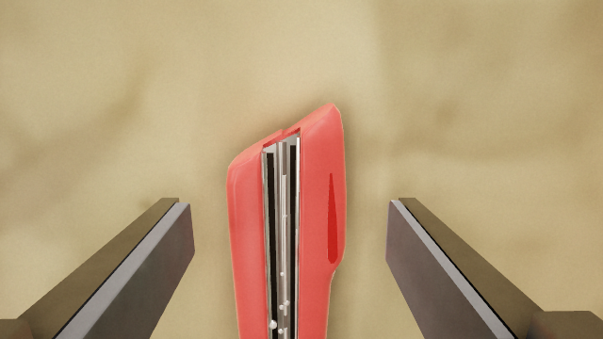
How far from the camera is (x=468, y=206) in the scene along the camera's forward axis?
0.309ft

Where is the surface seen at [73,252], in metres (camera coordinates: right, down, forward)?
(-0.071, 0.026, 0.097)

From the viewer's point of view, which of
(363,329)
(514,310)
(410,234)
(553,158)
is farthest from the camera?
(363,329)

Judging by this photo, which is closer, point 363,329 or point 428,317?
point 428,317

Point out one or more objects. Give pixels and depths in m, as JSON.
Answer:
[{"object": "red utility knife", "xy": [305, 220], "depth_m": 0.079}]

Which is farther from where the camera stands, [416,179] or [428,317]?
[416,179]

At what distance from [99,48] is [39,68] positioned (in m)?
0.02

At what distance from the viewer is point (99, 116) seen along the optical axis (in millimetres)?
80

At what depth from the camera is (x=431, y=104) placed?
0.268ft

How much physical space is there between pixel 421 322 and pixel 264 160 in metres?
0.05

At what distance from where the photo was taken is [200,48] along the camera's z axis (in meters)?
0.07

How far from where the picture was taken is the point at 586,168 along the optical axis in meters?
0.09

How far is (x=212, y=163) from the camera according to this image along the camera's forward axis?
8.6cm

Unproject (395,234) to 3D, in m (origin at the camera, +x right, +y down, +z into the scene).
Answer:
(0.021, 0.015, 0.070)

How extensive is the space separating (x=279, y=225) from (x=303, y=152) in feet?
0.08

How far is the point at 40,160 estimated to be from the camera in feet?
0.28

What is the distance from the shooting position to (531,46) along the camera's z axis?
7.7 cm

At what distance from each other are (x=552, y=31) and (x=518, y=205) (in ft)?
0.16
